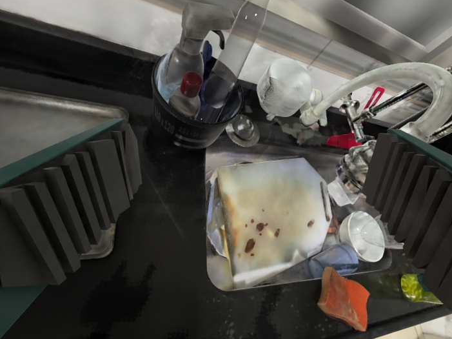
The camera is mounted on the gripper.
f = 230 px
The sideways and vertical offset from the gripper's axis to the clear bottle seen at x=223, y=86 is 6.0 centimeters to the left and 3.0 centimeters down.
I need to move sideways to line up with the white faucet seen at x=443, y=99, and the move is 17.6 centimeters to the right.
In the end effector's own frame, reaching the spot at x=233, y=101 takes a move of 4.7 centimeters to the left, 6.6 centimeters down and 41.8 centimeters forward.
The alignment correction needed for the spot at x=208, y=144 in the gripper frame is 9.9 centimeters to the left and 15.0 centimeters down.
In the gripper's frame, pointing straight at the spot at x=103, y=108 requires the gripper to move down.
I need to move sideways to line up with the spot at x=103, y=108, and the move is 27.9 centimeters to the left.
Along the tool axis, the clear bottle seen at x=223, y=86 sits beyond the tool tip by 37.7 centimeters.
